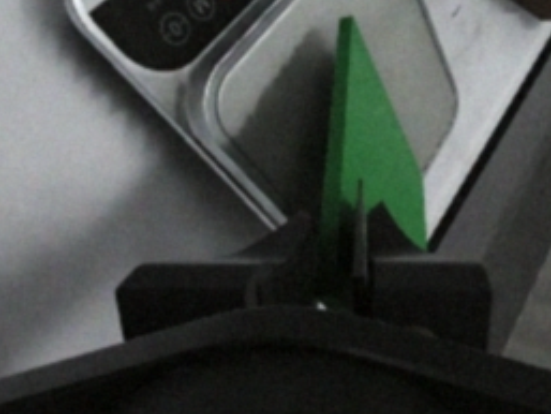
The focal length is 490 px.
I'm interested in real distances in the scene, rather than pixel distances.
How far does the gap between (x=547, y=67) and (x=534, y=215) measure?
20.4 centimetres

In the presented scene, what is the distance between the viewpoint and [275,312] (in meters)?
0.065

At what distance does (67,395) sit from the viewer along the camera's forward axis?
0.069 metres

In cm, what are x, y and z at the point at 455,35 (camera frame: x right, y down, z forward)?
(13.7, -13.0, 34.2)

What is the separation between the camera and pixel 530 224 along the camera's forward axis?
0.335m

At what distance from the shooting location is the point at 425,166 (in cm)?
28.7

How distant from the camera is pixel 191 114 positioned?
7.52 inches

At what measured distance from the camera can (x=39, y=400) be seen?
0.230 ft

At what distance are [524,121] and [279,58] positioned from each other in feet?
1.055

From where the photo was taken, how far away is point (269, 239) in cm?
12.5

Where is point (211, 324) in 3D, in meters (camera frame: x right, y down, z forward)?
(-0.007, 0.014, 0.067)

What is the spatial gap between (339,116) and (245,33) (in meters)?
0.052

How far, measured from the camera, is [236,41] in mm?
185

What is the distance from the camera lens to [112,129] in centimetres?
20.5

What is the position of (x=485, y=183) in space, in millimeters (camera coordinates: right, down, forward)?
(185, -20, 401)

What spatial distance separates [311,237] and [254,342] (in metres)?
0.078
